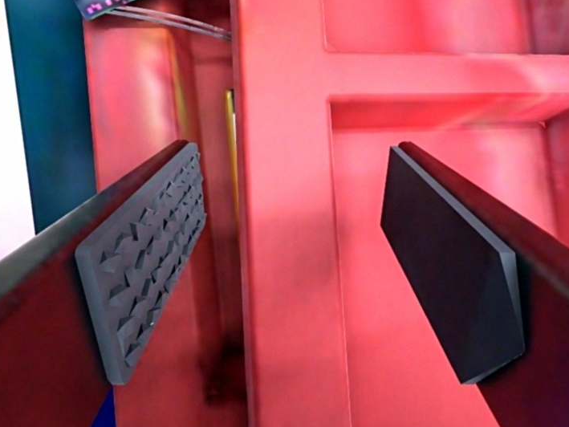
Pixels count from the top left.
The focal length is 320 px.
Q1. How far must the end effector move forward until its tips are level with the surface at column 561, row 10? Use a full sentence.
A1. The remaining forward travel before the fingers are even with the surface at column 561, row 10 is 5.4 centimeters.

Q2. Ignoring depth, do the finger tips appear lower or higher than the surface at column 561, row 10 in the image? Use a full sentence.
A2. In the image, the finger tips appear lower than the surface at column 561, row 10.

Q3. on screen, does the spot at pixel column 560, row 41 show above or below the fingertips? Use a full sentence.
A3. In the image, the spot at pixel column 560, row 41 is above the fingertips.

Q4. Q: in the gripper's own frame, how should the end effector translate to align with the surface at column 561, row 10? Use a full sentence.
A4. To aim the arm at the surface at column 561, row 10, jog it 10.2 centimeters to the right and 4.9 centimeters up.

